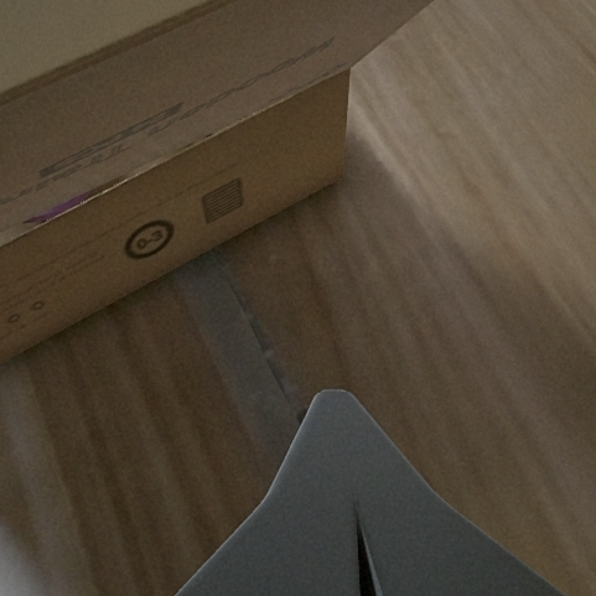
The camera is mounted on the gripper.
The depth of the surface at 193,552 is 9.4 inches.
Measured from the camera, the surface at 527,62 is 13.7 inches away.
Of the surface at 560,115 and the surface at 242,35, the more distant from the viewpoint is the surface at 560,115.
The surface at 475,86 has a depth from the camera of 13.4 inches.
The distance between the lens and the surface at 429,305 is 11.1 inches.
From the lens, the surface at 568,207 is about 12.0 inches away.
